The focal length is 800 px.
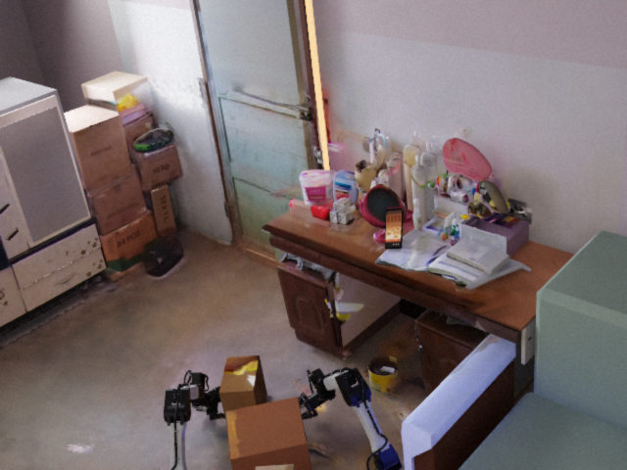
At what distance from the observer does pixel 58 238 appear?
4257 millimetres

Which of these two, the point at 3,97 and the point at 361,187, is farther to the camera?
the point at 3,97

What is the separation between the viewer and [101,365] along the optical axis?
12.841 feet

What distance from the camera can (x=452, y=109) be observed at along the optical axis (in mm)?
3246

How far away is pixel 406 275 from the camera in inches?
122.98

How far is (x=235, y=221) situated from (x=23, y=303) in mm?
1241

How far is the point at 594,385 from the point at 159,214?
2774 mm

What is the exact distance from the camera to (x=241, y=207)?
176.11 inches

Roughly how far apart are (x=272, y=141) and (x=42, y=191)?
1.203 m

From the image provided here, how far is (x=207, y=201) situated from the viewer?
477.2 cm

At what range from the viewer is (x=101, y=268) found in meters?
4.492

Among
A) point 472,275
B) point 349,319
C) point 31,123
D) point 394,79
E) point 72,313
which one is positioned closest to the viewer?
point 472,275

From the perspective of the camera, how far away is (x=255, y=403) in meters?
3.333

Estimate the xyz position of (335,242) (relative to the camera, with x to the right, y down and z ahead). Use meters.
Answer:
(0.093, 0.031, 3.403)

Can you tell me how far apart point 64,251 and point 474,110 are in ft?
7.655

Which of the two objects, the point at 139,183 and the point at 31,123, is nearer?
the point at 31,123

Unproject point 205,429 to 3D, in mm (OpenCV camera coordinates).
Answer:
(-465, 835, 3446)
